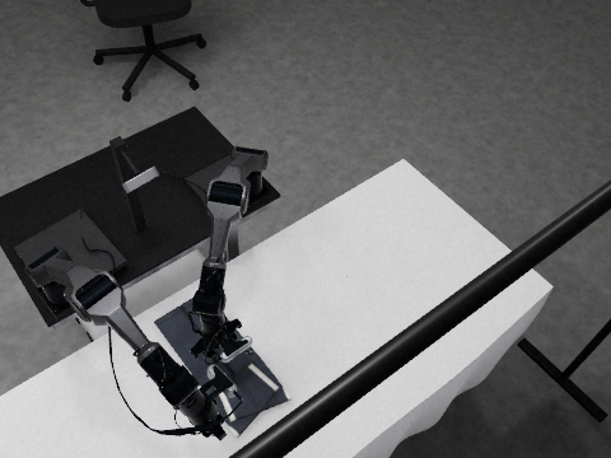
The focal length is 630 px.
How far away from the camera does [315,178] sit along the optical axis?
306.0 centimetres

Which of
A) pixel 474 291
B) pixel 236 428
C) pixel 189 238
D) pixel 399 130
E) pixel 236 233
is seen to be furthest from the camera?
pixel 399 130

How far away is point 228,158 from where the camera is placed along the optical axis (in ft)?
6.267

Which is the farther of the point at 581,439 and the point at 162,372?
the point at 581,439

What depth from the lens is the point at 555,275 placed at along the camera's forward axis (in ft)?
9.134

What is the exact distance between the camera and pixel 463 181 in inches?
121.85

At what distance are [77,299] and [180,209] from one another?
60.5 centimetres

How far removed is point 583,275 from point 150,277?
1854 millimetres

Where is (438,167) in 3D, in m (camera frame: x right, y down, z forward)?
(0.659, -0.308, 3.144)

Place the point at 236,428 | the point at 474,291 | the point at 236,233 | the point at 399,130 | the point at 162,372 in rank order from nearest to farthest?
the point at 474,291 < the point at 162,372 < the point at 236,428 < the point at 236,233 < the point at 399,130

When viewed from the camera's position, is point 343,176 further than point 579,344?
Yes

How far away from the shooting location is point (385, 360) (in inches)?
20.31

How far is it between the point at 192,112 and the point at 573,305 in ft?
5.837

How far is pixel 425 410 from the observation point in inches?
67.55

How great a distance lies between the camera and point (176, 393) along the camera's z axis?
1.210 meters

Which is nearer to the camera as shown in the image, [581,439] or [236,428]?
[236,428]

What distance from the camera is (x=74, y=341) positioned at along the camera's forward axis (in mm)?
2474

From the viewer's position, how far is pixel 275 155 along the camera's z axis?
314.1 cm

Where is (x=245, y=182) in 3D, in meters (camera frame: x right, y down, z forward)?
(-0.145, -0.112, 1.497)

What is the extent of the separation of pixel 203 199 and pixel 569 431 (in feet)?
5.323

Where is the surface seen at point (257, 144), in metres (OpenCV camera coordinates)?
(-0.244, -0.432, 3.183)

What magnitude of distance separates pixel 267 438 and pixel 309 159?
2.711 meters

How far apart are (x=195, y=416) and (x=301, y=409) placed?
875 mm
